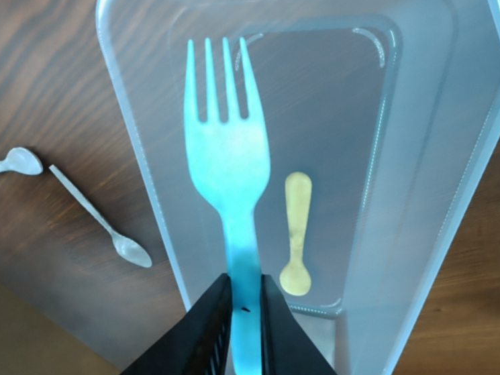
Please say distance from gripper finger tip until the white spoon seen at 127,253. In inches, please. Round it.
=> It measures 10 in.
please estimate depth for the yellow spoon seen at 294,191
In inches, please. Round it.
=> Close to 8 in.
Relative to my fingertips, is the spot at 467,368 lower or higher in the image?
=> The spot at 467,368 is lower in the image.
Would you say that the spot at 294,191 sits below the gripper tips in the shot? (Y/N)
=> N.
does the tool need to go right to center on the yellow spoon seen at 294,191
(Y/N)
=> Y.
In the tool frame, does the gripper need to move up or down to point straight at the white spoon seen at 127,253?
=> It's down.
